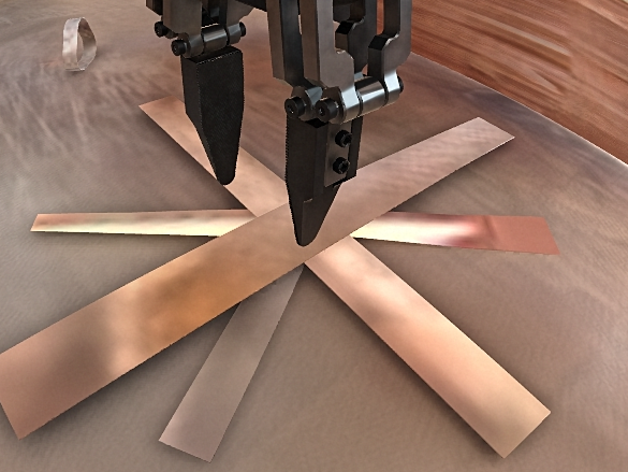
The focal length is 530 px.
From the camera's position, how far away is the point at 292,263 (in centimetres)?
22.5

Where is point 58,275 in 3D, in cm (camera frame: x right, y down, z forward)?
(-11.8, 1.6, 22.6)

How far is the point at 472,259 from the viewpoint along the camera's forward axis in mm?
244

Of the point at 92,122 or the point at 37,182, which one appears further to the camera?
the point at 92,122

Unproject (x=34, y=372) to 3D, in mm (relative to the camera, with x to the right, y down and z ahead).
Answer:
(-104, 48, 174)

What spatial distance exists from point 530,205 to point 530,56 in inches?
32.32

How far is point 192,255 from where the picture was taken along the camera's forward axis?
8.85 inches

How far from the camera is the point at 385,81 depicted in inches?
5.71

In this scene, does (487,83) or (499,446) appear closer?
(499,446)

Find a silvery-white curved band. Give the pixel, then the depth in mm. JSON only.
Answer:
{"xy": [70, 52], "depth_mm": 378}

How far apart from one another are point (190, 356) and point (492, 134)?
23.6 cm

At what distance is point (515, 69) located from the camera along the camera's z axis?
3.293ft

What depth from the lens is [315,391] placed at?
0.616 feet

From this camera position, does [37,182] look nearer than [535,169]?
Yes

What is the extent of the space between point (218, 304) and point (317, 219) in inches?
2.05

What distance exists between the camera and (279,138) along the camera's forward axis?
317 millimetres

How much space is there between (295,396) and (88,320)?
86 mm

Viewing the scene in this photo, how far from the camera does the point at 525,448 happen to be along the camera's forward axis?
171 mm
